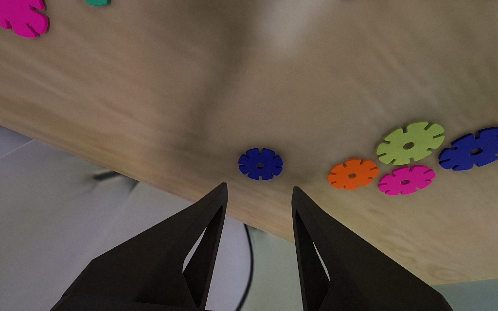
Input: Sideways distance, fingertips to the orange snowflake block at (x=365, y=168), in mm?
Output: right: 72 millimeters
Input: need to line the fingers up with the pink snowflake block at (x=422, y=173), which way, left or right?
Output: right
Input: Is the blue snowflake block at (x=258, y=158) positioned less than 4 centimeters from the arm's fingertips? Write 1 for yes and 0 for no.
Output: 1
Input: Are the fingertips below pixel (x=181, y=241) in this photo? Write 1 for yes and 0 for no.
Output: 0
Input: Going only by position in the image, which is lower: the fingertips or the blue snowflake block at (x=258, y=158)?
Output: the fingertips
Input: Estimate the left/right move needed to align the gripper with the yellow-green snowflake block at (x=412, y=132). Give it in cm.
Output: right: 8.4 centimeters
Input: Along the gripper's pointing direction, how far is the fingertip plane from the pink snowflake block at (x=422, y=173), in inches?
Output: 0.7 inches
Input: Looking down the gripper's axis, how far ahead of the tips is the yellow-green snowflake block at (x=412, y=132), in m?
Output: 0.010 meters
